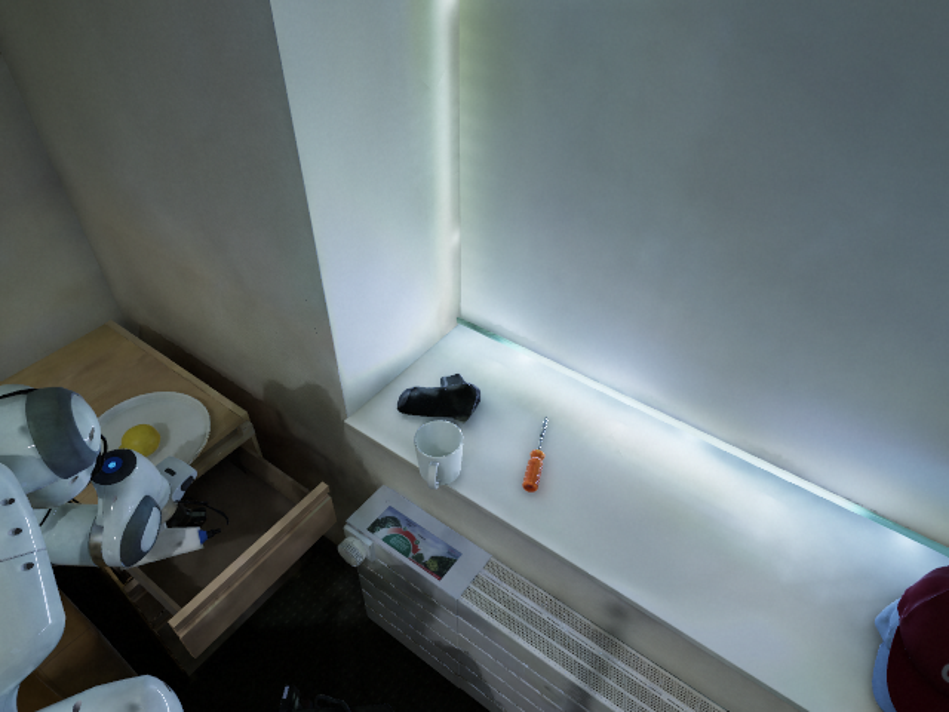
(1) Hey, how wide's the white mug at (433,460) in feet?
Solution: 0.3
